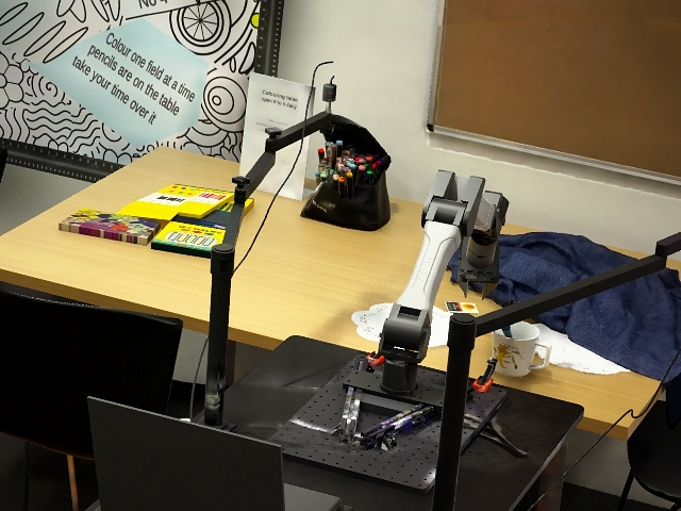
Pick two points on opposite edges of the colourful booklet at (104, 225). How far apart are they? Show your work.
Physical span ≈ 21.1 cm
Edge pixels: (65, 218), (155, 234)
Span in pixels = sqrt((155 - 65)^2 + (234 - 218)^2) = 91 px
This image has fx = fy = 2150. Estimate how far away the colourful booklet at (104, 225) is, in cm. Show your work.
Distance from the camera = focal length * physical span / span in pixels = 2150 * 21.1 / 91 = 498.5 cm
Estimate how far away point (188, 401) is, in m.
4.705
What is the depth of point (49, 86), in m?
5.543
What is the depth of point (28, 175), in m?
5.664
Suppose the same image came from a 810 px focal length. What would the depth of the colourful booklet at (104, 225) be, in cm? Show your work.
Distance from the camera = focal length * physical span / span in pixels = 810 * 21.1 / 91 = 187.8 cm
